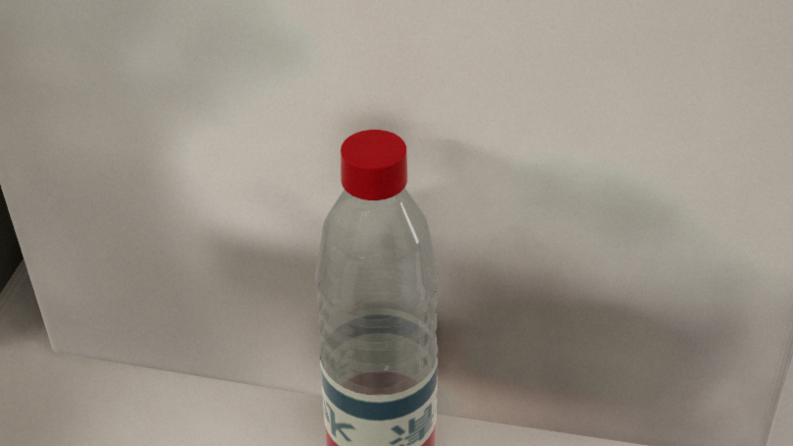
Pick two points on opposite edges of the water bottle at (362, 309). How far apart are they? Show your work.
Actual size ~ 6.0 cm
Endpoints: (317, 309), (435, 309)
Size in pixels = 435 - 317 = 118 px
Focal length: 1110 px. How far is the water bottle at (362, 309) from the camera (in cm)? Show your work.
Depth = focal length * actual size / size in pixels = 1110 * 6.0 / 118 = 56.4 cm
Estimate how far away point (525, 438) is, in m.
0.662
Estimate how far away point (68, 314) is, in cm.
69.0
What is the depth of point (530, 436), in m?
0.663
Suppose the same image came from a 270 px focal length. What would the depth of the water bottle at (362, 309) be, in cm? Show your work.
Depth = focal length * actual size / size in pixels = 270 * 6.0 / 118 = 13.7 cm
